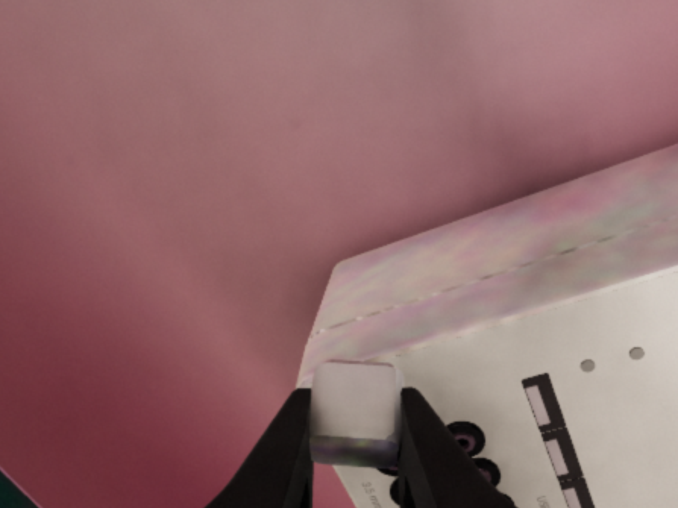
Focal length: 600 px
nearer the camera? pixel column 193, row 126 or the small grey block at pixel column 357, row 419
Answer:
The small grey block at pixel column 357, row 419.
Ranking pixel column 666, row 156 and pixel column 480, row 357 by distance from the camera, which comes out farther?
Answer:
Pixel column 666, row 156.
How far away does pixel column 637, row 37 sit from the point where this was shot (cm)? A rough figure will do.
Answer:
17 centimetres.
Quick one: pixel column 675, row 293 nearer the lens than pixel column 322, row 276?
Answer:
Yes.
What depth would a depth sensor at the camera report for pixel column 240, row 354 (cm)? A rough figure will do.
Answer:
23 centimetres.
